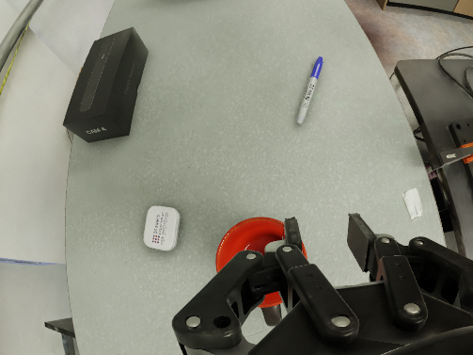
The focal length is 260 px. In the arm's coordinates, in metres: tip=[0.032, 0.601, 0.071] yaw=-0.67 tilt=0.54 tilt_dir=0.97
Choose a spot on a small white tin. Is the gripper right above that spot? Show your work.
Small white tin: at (160, 222)
Where the gripper would land: (306, 241)
Offset right in the picture ≈ -0.196 m
Offset up in the picture ≈ 0.026 m
Picture right, in the arm's axes = (cos(yaw), sin(yaw)) = (cos(-0.67), sin(-0.67)) = (0.784, -0.621)
Picture up, in the arm's axes = (-sin(yaw), cos(yaw)) = (0.621, 0.784)
Move = offset right × picture right + offset up × picture up = -0.196 × (0.784, -0.621) + 0.026 × (0.621, 0.784) = (-0.138, 0.142) m
Target = tip + move = (0.032, 0.601) + (-0.138, 0.142) = (-0.106, 0.743) m
Distance to move = √((-0.138)² + 0.142²) = 0.198 m
Lined up (within 0.02 m)? 0.198 ≥ 0.02, so no
